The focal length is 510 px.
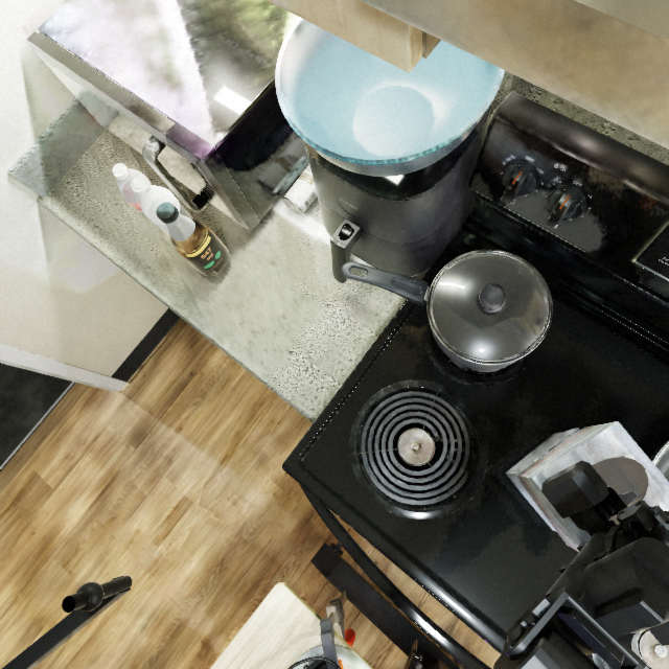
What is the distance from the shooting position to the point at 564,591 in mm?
419

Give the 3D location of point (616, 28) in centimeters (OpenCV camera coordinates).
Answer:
(7.3, -7.9, 13.1)

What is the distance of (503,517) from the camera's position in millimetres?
827

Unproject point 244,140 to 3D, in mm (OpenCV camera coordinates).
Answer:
(-156, -334, 876)

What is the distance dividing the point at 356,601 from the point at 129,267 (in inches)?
46.00

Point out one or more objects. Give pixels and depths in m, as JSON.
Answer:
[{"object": "oven door handle", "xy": [411, 607], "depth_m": 0.870}, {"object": "dark bottle", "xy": [197, 237], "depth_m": 0.960}, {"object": "grey saucepan", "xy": [418, 296], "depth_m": 0.856}]

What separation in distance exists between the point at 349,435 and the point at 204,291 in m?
0.440

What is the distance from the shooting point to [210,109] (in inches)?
33.38

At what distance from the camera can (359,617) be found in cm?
163.4

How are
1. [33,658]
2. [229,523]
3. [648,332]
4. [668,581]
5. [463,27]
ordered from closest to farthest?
1. [463,27]
2. [668,581]
3. [33,658]
4. [648,332]
5. [229,523]

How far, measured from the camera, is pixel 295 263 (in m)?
1.057

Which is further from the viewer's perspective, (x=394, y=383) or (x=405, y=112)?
(x=394, y=383)

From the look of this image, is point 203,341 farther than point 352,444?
Yes

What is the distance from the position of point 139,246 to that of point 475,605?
3.149ft

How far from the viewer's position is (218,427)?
73.68 inches

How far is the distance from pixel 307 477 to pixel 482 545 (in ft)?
1.004

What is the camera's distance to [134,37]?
3.006 feet

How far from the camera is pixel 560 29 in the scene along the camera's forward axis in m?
0.142
